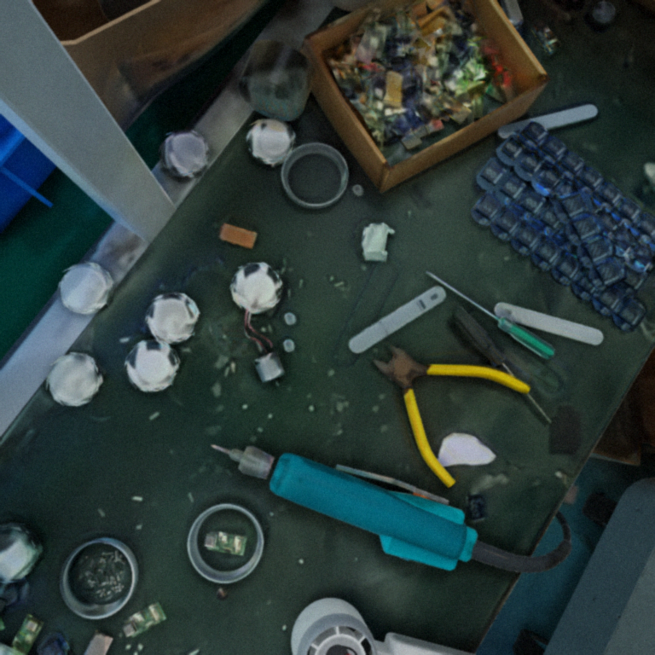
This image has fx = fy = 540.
How far is the spot at (101,437) from me, looking through this camera?
A. 10.7 inches
B. 6.5 inches
C. 17.7 inches
C.

distance the white strip near (532,315) and the white scrap near (459,453)
A. 1.8 inches
B. 5.3 inches
C. 3.1 inches
D. 1.0 inches
B.

what is distance of the spot at (38,405) to the camera
A. 17.8 inches
B. 9.0 inches
C. 35.2 inches
A.

Give me the direct distance from the spot at (38,405) to the spot at (101,437).
A. 2.3 inches
B. 4.7 inches
A.

If you stretched a string from the spot at (326,453) straight to the spot at (447,113), how long would it be?
A. 38.6 inches
B. 12.2 inches
C. 21.7 inches
D. 6.9 inches
B.

Can you tell how far the spot at (326,453) is from the camera?
A. 17.7 inches
B. 1.9 inches
C. 4.0 inches
D. 8.4 inches
A.

Under 30 inches from the camera, the white scrap near (459,453)?
A. Yes
B. No
A.

i need the depth for the white strip near (532,315)
A. 4.4 inches
B. 9.1 inches
C. 18.4 inches
D. 2.2 inches
C.

